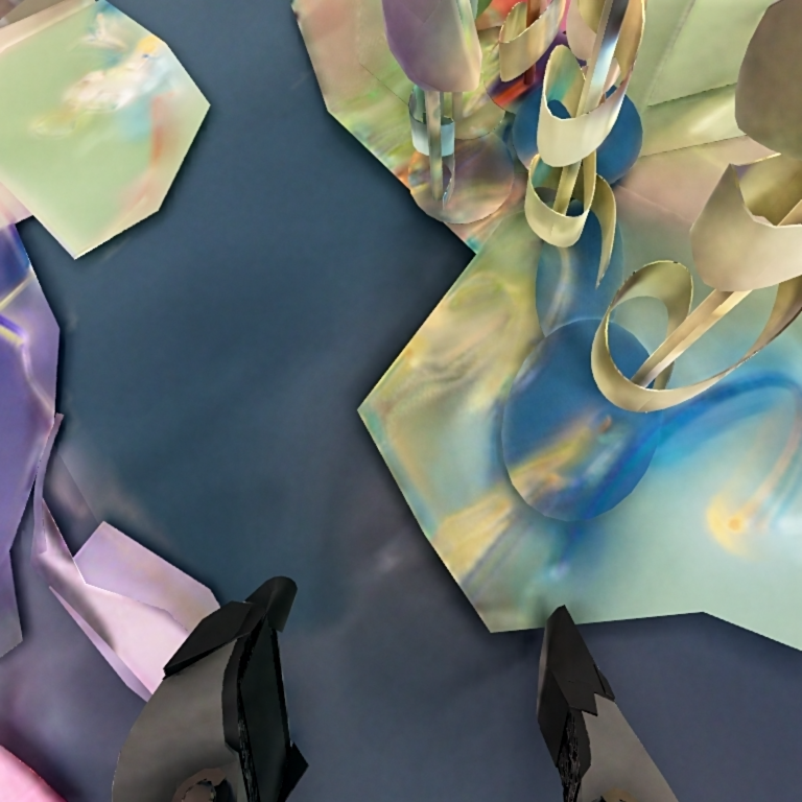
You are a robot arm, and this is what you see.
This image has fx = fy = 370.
the lilac paper sheet @ (x=96, y=585) left-right relation to gripper: Left.
point (x=249, y=531) along-axis offset from the fingertips: 0.03 m.
distance, fingertips to point (x=721, y=17): 0.26 m.
remaining stroke from the jaw tips to the lilac paper sheet @ (x=96, y=585): 0.03 m.
